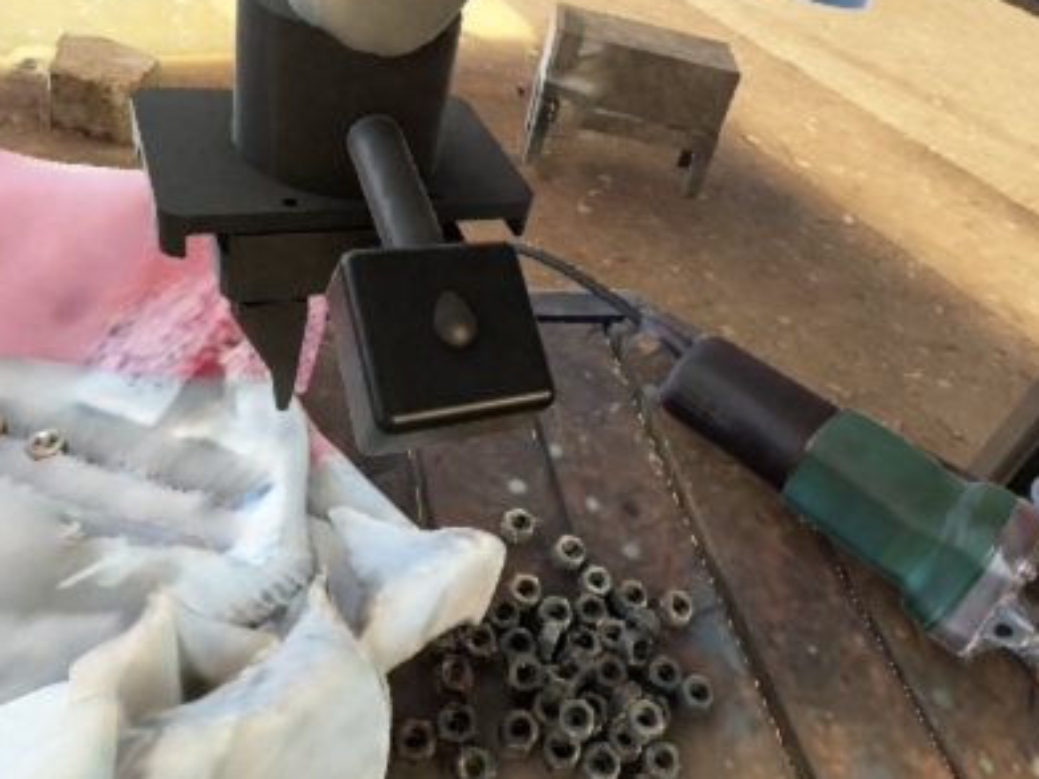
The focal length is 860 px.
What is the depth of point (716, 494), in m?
0.42
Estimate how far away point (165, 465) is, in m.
0.34
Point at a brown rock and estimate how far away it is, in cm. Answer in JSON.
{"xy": [96, 94], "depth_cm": 158.9}
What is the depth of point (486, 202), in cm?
24.7
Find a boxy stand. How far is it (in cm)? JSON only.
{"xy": [613, 75], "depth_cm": 183.9}
